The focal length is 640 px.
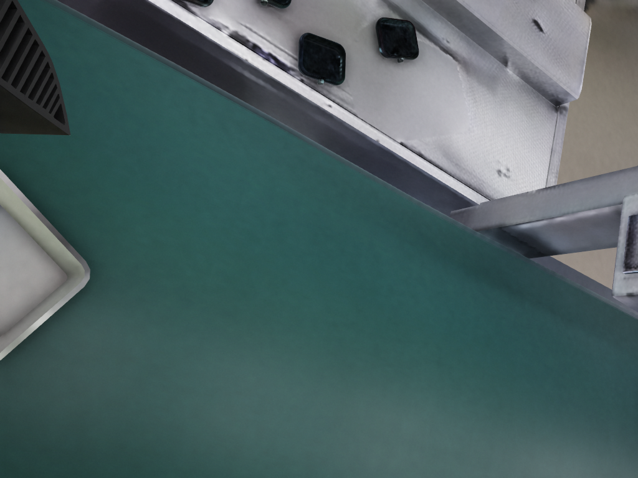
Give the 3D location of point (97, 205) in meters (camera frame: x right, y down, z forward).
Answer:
(-0.136, -0.020, 0.390)

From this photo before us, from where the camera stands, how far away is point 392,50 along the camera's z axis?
594 millimetres

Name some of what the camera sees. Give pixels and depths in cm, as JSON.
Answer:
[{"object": "black watch case", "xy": [390, 30], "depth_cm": 59.7}]

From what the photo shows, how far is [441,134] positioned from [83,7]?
337 millimetres

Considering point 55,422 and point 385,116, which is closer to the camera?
point 55,422

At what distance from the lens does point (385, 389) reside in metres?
0.492

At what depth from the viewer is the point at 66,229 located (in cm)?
37.8

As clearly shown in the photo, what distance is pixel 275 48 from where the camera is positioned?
525mm

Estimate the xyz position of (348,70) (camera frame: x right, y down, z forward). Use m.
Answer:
(0.026, -0.150, 0.566)

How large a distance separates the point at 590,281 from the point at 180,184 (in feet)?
5.682

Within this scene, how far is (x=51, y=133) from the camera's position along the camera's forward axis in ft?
0.518

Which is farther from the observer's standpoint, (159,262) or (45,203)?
(159,262)

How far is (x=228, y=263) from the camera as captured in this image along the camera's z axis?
434mm

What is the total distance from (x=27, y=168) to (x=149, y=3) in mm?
172

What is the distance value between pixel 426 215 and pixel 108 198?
0.267m

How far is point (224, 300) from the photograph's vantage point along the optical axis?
428mm

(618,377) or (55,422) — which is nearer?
(55,422)

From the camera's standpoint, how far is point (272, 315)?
17.58 inches
